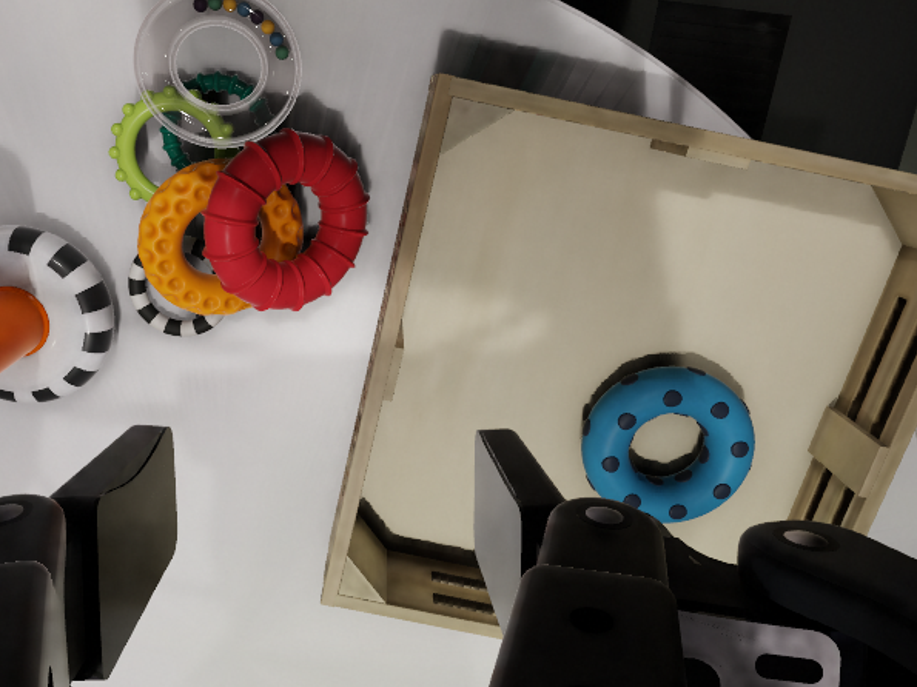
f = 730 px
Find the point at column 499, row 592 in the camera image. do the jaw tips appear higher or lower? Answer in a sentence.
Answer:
In the camera image, the jaw tips appear higher than the point at column 499, row 592.
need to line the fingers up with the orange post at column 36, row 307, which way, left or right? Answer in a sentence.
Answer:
Aligning the TCP with the orange post at column 36, row 307 requires a shift to the left.
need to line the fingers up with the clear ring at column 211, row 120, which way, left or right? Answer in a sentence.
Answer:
Aligning the TCP with the clear ring at column 211, row 120 requires a shift to the left.
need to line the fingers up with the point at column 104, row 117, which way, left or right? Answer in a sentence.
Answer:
Aligning the TCP with the point at column 104, row 117 requires a shift to the left.
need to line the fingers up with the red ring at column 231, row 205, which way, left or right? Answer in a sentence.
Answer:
Aligning the TCP with the red ring at column 231, row 205 requires a shift to the left.
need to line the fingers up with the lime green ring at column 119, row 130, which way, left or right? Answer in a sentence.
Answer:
Aligning the TCP with the lime green ring at column 119, row 130 requires a shift to the left.
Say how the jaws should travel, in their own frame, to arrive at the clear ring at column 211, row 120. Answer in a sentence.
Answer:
Using the gripper's own axes, the move from the fingertips to the clear ring at column 211, row 120 is 67 mm to the left, 92 mm up and 239 mm forward.
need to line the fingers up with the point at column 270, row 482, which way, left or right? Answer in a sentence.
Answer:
Aligning the TCP with the point at column 270, row 482 requires a shift to the left.
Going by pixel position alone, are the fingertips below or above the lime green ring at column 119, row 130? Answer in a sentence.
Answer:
In the camera image, the fingertips are below the lime green ring at column 119, row 130.
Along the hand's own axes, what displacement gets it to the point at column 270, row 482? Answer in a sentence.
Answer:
The TCP reaches the point at column 270, row 482 after a tool-frame translation of 52 mm to the left, 122 mm down and 323 mm forward.
